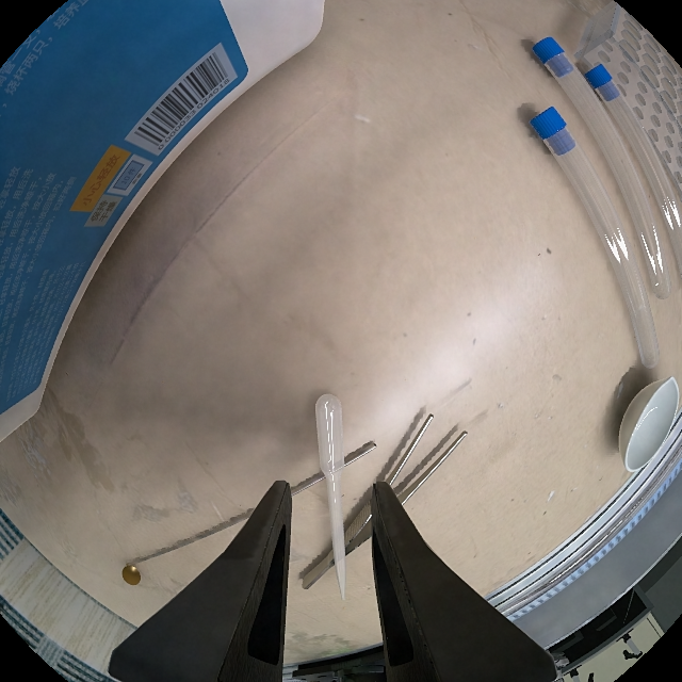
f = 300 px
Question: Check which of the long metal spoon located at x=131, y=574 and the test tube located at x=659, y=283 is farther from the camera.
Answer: the long metal spoon

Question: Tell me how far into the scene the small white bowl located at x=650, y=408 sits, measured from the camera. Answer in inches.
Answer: 5.0 in

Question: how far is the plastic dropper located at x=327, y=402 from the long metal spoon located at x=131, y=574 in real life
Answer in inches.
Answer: 9.7 in

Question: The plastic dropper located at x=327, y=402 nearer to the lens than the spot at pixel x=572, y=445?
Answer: yes

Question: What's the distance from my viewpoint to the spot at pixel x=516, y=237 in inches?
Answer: 4.2 in

